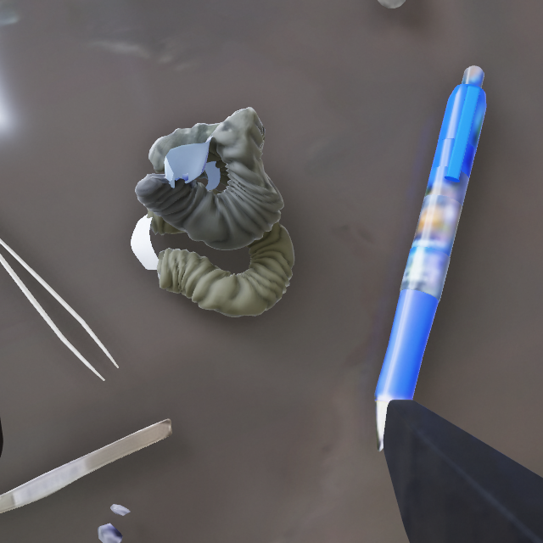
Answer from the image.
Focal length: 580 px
### Say the move that gets the fingers lined up with the blue pen @ (x=445, y=209). Measure in cm. Round it. Write numbers in words.
Right nine centimetres, then up one centimetre

### Up or down, and how much, to bring the fingers in line with the thin flat strip @ (x=73, y=471) in the wrist camera picture (cm)? Round it. Write numbers in words.
Down eight centimetres

### Could you tell me how far to the left or right the thin flat strip @ (x=73, y=471) is from the fingers (cm)? Round it. Write numbers in words.
Left five centimetres

### What is the lateral distance, with direction, from the gripper tips to pixel (x=285, y=290) (cm)? Round it. Write numbers in words.
Right three centimetres

